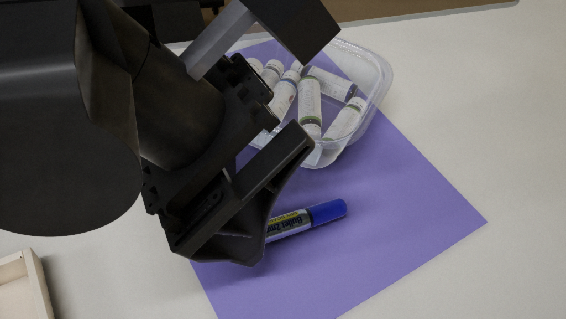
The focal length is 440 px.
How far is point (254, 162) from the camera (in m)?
0.252
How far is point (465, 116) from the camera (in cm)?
50.8
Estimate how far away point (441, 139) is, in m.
0.482
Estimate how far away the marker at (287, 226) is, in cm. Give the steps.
Actual size ≈ 1.8 cm
Endpoints: (283, 214), (290, 234)
Size in the image = sqrt((290 - 283)^2 + (234 - 214)^2) = 21 px
Distance from the camera = focal length * actual size / size in the image = 440 * 1.8 / 21 = 37.7 cm
